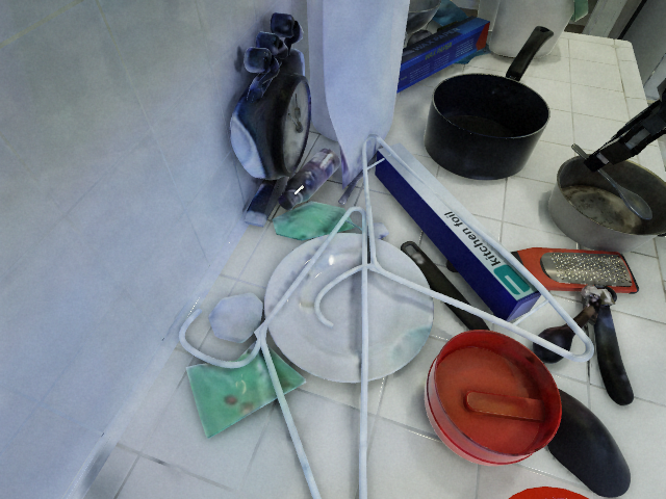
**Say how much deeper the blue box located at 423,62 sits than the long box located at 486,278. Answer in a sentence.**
Along the optical axis, the blue box located at 423,62 lies beyond the long box located at 486,278 by 323 millimeters.

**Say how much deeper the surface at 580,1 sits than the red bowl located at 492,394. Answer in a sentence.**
Along the optical axis, the surface at 580,1 lies beyond the red bowl located at 492,394 by 359 millimeters.

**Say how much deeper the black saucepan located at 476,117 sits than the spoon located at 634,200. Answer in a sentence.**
Along the optical axis, the black saucepan located at 476,117 lies beyond the spoon located at 634,200 by 202 millimeters.

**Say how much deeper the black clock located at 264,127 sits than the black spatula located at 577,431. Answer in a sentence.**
Along the optical axis, the black clock located at 264,127 lies beyond the black spatula located at 577,431 by 80 millimeters.

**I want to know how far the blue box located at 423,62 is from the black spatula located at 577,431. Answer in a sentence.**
Going straight from the blue box located at 423,62 to the black spatula located at 577,431 covers 695 millimeters.

